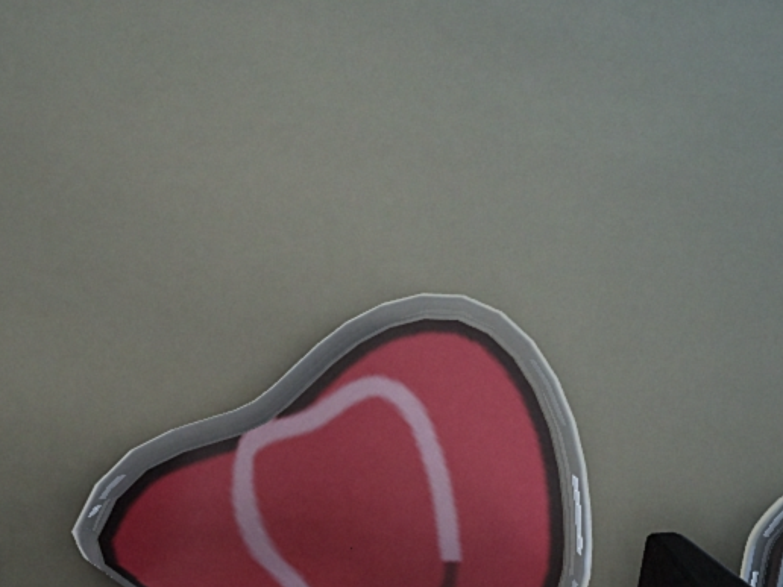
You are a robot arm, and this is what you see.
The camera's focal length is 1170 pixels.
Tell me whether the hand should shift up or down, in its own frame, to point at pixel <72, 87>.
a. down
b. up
b
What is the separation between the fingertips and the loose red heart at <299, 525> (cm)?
1.1 cm
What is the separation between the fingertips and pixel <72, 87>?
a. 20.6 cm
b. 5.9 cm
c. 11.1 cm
b
